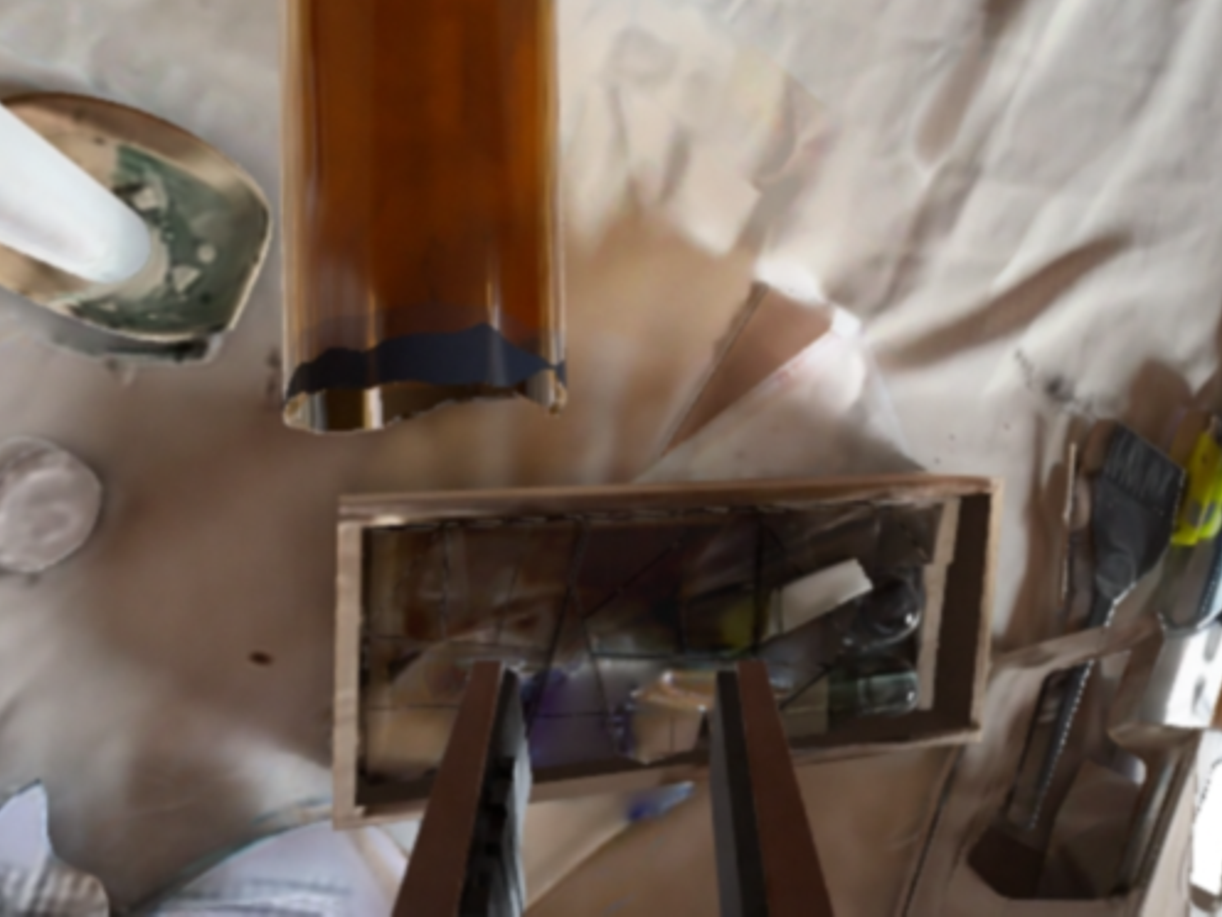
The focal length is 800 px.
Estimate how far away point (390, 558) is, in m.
0.22
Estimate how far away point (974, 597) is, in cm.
29.3
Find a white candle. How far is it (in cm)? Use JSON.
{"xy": [99, 247], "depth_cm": 19.2}
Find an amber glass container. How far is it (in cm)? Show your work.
Location: (407, 264)
Edge pixels: (280, 182), (561, 178)
Size in the image = √((561 − 280)² + (182 − 178)²) = 281 px
Physical size ≈ 7.0 cm
Distance = focal length × physical size / size in the image = 800 × 7.0 / 281 = 19.9 cm
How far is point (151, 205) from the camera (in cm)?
22.7
